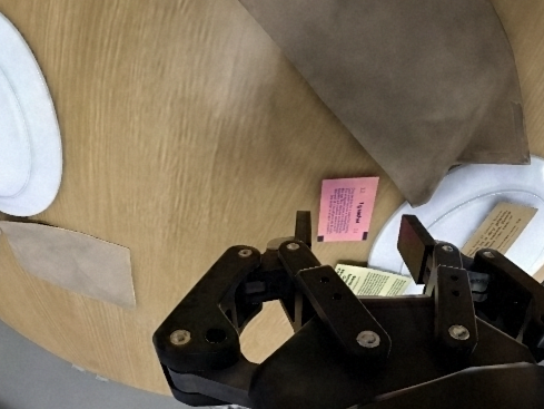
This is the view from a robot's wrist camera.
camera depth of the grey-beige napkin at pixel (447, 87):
13.4 cm
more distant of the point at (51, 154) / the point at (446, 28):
the point at (51, 154)
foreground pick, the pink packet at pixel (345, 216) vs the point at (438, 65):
the point at (438, 65)
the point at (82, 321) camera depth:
34.7 cm
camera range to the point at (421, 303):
9.0 cm
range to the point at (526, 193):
16.5 cm
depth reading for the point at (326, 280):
9.5 cm
